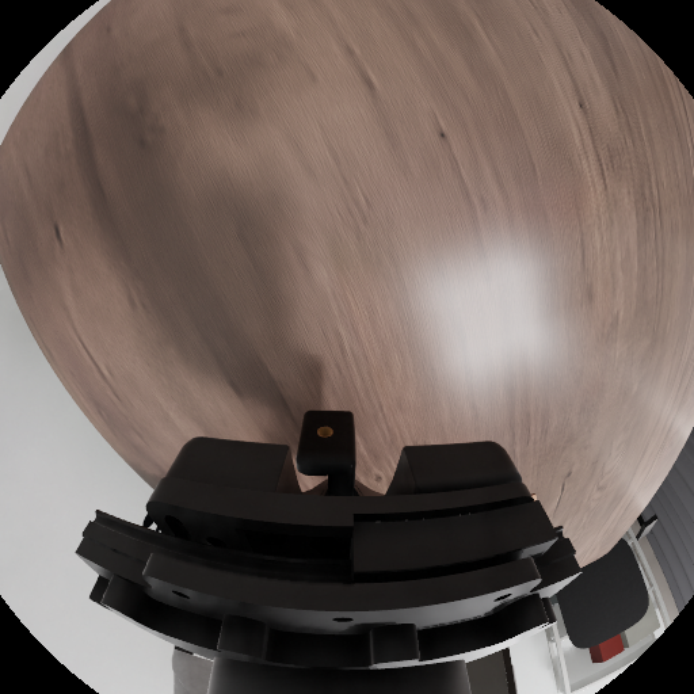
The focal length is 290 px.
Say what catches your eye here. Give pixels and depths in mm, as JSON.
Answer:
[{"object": "black bracket", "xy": [320, 433], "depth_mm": 125}]

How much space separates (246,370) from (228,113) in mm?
140

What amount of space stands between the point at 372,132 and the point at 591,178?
122 mm

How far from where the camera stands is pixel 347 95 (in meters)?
0.096

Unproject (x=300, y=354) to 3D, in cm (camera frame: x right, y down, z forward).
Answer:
(-2.5, 0.4, 15.8)

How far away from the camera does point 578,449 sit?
0.651 feet

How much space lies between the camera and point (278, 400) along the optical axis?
17.4 cm

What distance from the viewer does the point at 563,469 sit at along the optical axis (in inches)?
8.34

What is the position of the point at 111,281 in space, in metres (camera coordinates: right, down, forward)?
(-0.146, -0.041, 0.138)

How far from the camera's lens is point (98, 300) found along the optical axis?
0.144 m

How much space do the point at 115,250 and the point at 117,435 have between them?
179 mm

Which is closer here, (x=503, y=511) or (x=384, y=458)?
(x=503, y=511)

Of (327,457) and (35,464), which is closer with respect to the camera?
(327,457)

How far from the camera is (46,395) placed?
0.328 metres

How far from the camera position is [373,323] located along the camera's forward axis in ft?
0.487

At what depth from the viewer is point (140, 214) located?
0.395ft

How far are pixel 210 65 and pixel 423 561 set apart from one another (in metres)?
0.187

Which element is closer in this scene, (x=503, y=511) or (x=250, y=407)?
(x=503, y=511)
